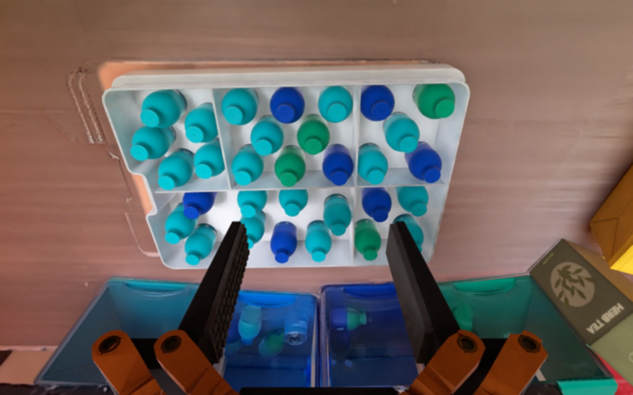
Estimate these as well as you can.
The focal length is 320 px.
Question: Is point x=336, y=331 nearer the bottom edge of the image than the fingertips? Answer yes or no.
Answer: yes

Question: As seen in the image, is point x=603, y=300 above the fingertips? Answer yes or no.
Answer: no

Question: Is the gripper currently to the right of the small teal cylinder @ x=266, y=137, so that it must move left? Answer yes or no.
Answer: yes

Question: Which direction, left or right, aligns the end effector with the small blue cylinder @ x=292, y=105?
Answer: left

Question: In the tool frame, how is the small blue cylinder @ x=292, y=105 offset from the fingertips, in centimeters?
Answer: 1.8 centimeters to the left; 4.5 centimeters up; 7.5 centimeters forward

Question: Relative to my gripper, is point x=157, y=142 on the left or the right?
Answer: left

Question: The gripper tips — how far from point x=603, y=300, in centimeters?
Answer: 27.7 centimeters

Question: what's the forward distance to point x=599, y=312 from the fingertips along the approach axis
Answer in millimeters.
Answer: 41 millimeters

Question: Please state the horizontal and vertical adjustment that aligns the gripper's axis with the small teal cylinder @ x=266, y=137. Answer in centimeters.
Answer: 3.7 centimeters to the left; 2.2 centimeters up

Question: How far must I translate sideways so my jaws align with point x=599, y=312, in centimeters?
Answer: 24.5 centimeters to the right

